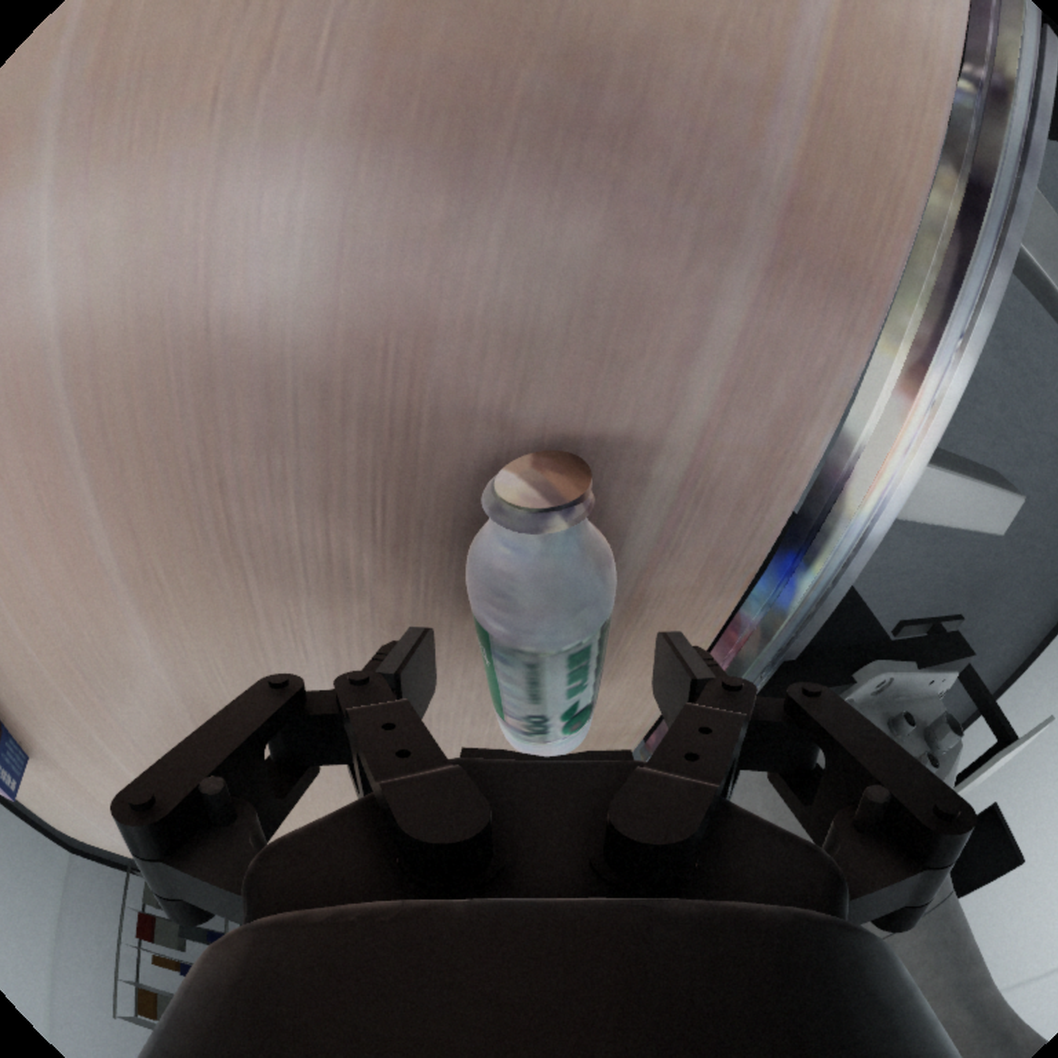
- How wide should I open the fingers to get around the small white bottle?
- 0.039 metres
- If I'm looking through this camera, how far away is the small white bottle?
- 0.123 metres
